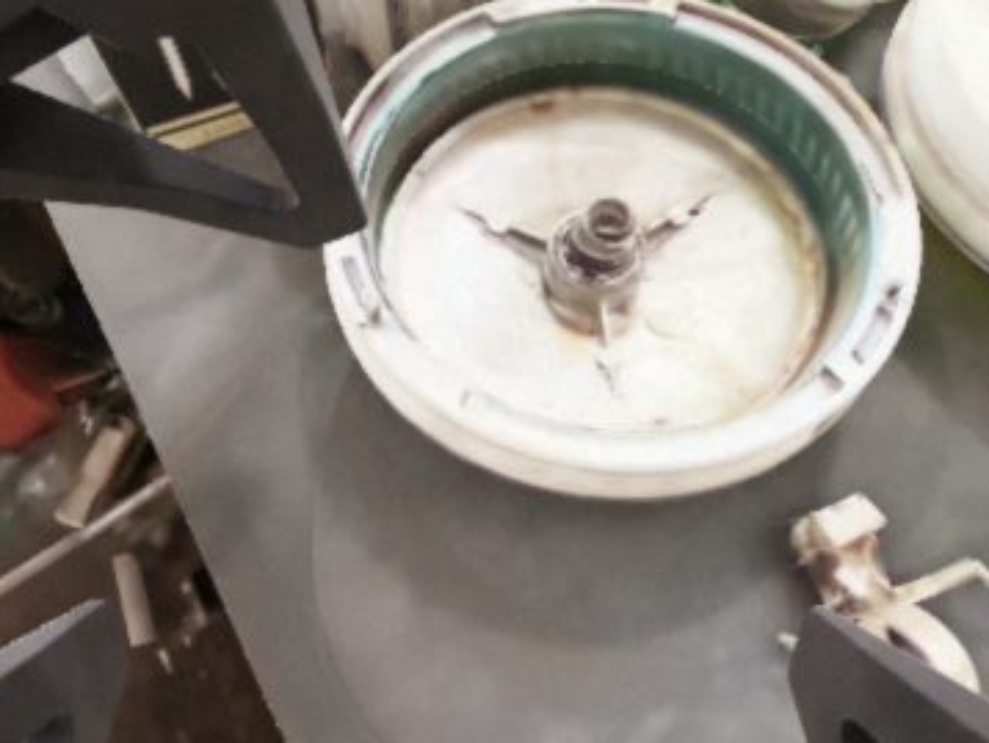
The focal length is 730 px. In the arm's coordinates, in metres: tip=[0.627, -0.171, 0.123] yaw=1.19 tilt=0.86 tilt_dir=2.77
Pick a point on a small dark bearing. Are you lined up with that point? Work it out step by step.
Small dark bearing: pixel (598, 222)
Where the gripper would land if lowered vertically: (462, 677)
Error right in the picture: about 0.051 m
Error up in the picture: about 0.158 m
Picture right, in the arm's axes = (cos(yaw), sin(yaw)) = (cos(1.19), sin(1.19)) = (0.372, 0.928)
Picture up, in the arm's axes = (-sin(yaw), cos(yaw)) = (-0.928, 0.372)
Move = error right * picture right + error up * picture up = 0.051 * (0.372, 0.928) + 0.158 * (-0.928, 0.372) = (-0.128, 0.106) m
Goal = tip + move = (0.627, -0.171) + (-0.128, 0.106) = (0.499, -0.065) m
Distance to move = sqrt((-0.128)^2 + 0.106^2) = 0.166 m
Lined up (within 0.02 m)? 0.166 >= 0.02, so no
